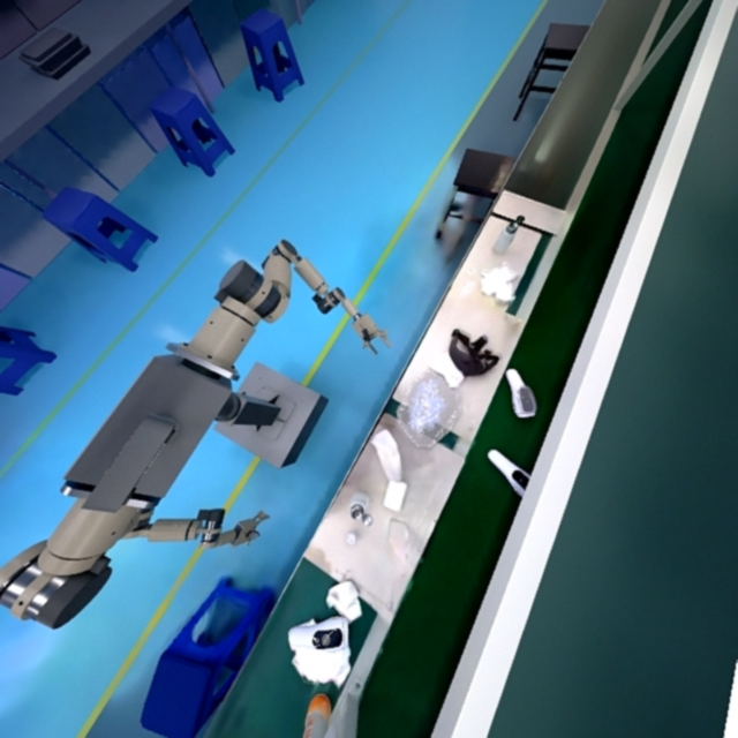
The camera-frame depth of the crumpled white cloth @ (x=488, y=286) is 102.7 cm.
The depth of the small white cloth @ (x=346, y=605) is 77.1 cm.
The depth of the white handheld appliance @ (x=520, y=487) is 80.6 cm.
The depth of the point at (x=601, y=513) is 37.0 cm.
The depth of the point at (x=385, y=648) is 75.9 cm.
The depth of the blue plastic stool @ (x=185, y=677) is 101.9 cm.
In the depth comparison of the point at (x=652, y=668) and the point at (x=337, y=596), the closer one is the point at (x=652, y=668).
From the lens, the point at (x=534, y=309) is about 102.7 cm away.
